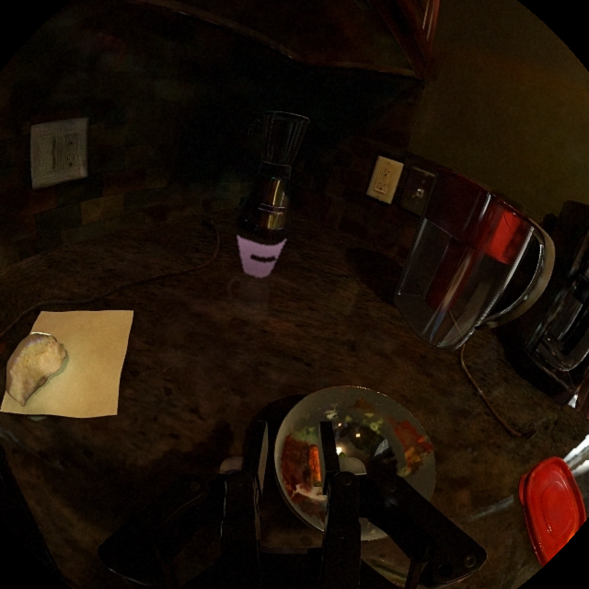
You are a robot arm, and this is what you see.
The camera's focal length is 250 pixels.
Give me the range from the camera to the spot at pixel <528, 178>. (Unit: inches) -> 14.9 in
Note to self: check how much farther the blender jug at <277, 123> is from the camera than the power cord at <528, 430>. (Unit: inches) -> 9.9 in
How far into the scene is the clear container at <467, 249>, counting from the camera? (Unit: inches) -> 10.4 in
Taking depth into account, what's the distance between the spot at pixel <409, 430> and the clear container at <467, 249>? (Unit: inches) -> 9.0 in
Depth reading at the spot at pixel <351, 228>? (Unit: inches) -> 28.5 in
